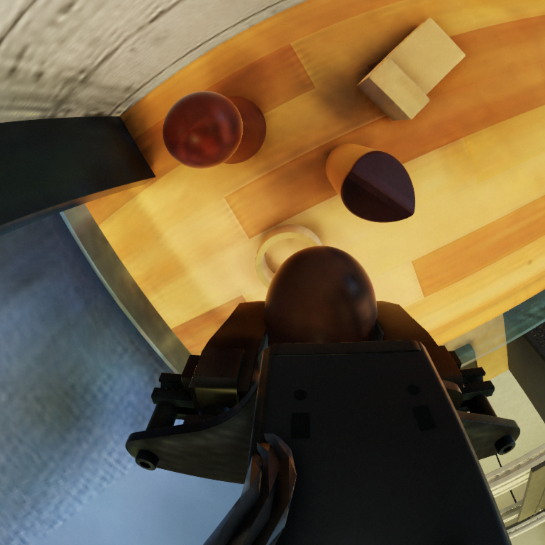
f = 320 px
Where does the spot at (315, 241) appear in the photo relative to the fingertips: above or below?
In the photo, the spot at (315, 241) is above the fingertips.
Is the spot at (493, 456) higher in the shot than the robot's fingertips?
No.
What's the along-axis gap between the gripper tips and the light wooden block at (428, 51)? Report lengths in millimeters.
In the pointing direction, the distance still to close between the jaws and the light wooden block at (428, 51) is 59 mm.
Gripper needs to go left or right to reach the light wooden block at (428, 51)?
The light wooden block at (428, 51) is positioned to the gripper's right.
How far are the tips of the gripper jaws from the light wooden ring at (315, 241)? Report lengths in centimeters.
Right now, the light wooden ring at (315, 241) is 6.1 cm from the gripper tips.
